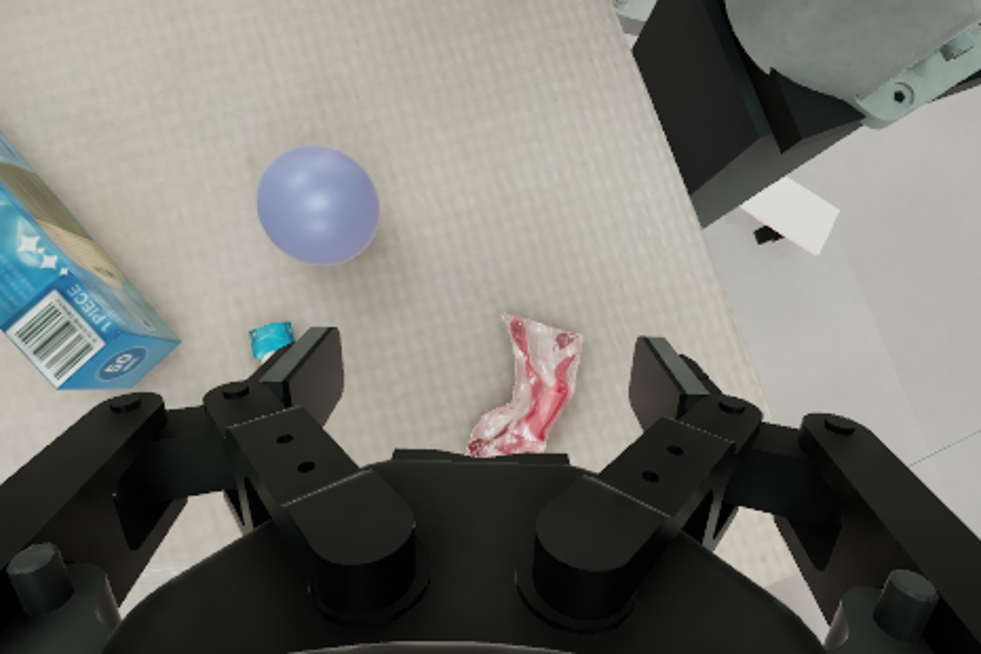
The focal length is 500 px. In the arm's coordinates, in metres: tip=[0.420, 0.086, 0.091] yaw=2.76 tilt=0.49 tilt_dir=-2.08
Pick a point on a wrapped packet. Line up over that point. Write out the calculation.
Wrapped packet: at (522, 429)
Going straight down, the gripper lands at: (473, 370)
Error right in the picture ≈ 0.029 m
Error up in the picture ≈ -0.034 m
Picture right, in the arm's axes = (cos(yaw), sin(yaw)) = (cos(2.76), sin(2.76)) = (-0.928, 0.372)
Picture up, in the arm's axes = (-sin(yaw), cos(yaw)) = (-0.372, -0.928)
Move = error right · picture right + error up · picture up = 0.029 · (-0.928, 0.372) + (-0.034) · (-0.372, -0.928) = (-0.014, 0.042) m
New position = tip + move = (0.420, 0.086) + (-0.014, 0.042) = (0.406, 0.128) m
Length of the move = √((-0.014)² + 0.042²) = 0.044 m
Lined up already (within 0.02 m)? 0.044 ≥ 0.02, so no
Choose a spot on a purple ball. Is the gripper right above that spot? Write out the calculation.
Purple ball: at (317, 207)
Going straight down, the gripper lands at: (473, 370)
Error right in the picture ≈ -0.080 m
Error up in the picture ≈ 0.075 m
Picture right, in the arm's axes = (cos(yaw), sin(yaw)) = (cos(2.76), sin(2.76)) = (-0.928, 0.372)
Picture up, in the arm's axes = (-sin(yaw), cos(yaw)) = (-0.372, -0.928)
Move = error right · picture right + error up · picture up = -0.080 · (-0.928, 0.372) + 0.075 · (-0.372, -0.928) = (0.046, -0.099) m
New position = tip + move = (0.420, 0.086) + (0.046, -0.099) = (0.466, -0.013) m
Length of the move = √(0.046² + (-0.099)²) = 0.109 m
Lined up (within 0.02 m)? 0.109 ≥ 0.02, so no
